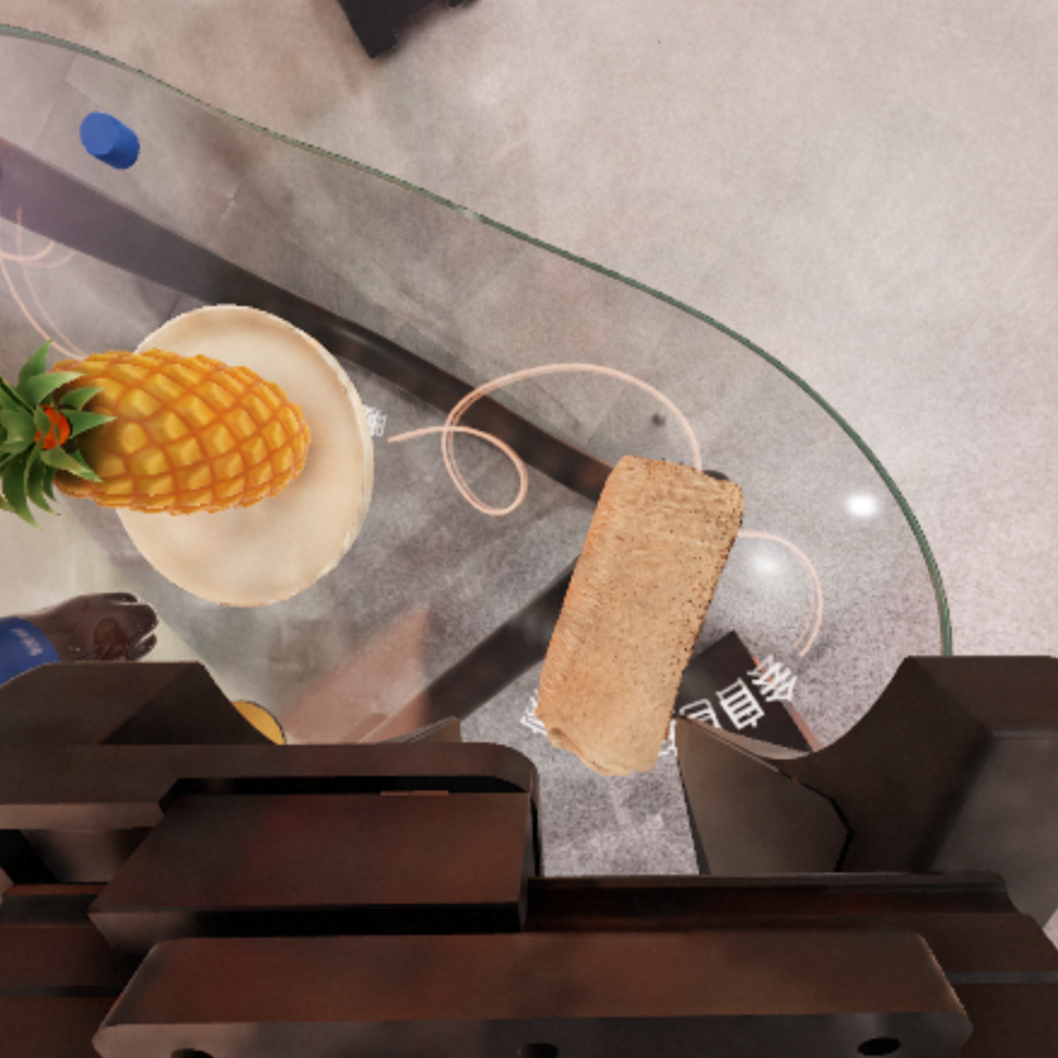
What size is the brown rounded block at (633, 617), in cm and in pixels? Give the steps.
Real size ≈ 16.8 cm
Edge pixels: (585, 763), (685, 465)
Apparent size = √((685 - 585)² + (763 - 465)²) = 314 px
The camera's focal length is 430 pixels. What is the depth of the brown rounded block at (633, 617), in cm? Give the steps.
Distance = focal length · real size / apparent size = 430 · 16.8 / 314 = 23.0 cm
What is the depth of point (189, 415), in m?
0.21
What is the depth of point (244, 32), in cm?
66.5
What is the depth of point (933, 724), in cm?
4.7
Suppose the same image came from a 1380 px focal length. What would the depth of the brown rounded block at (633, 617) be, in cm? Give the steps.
Distance = focal length · real size / apparent size = 1380 · 16.8 / 314 = 73.8 cm
